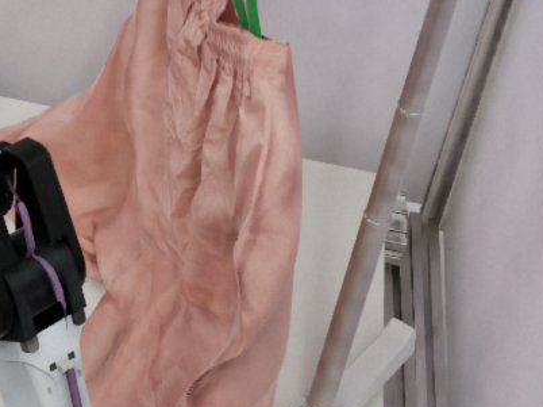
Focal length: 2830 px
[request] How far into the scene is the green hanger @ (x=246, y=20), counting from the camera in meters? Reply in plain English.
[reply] The green hanger @ (x=246, y=20) sits 2.3 m from the camera.
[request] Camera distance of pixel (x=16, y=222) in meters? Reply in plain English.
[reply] The camera depth at pixel (x=16, y=222) is 2.1 m.
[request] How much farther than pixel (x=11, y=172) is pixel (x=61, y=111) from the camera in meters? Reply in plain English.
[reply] The depth of pixel (x=61, y=111) exceeds that of pixel (x=11, y=172) by 0.6 m.
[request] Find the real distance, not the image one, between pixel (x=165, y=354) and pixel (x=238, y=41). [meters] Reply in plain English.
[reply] Between pixel (x=165, y=354) and pixel (x=238, y=41), the distance is 0.3 m.
